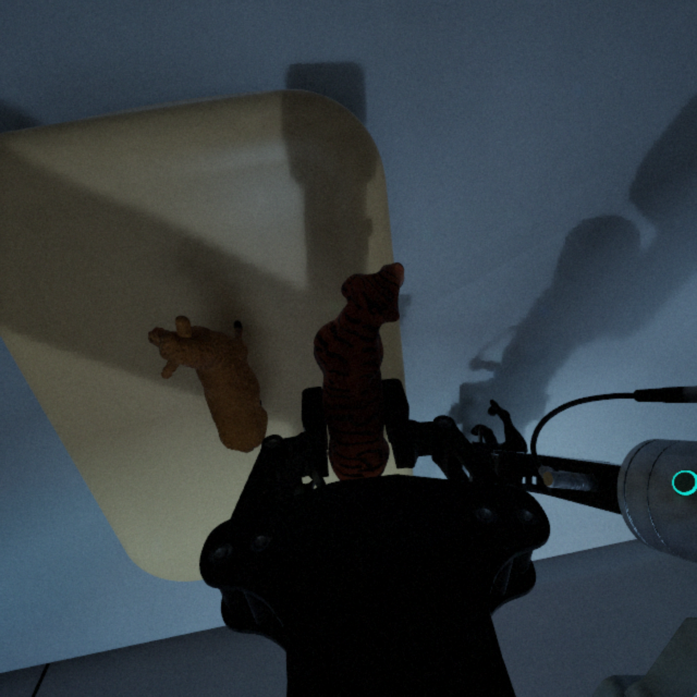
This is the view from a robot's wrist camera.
From this vantage point, how far off is the surface at (316,624)?
Maybe 8.9 cm.
How far is the surface at (43,133) from me, looking through this camera?
About 19.6 cm from the camera.
Out of the yellow animal toy @ (241,427) and the orange tiger toy @ (353,456), which is closer in?
The orange tiger toy, I think.
Tell me the distance from the viewpoint to the surface at (636,500).
About 19.9 cm.
Checking: how far is the surface at (26,539) from my camera right now?
39.4 cm or so.
Can you tell how far the surface at (362,89) is from the camera?
The depth is 26.7 cm.
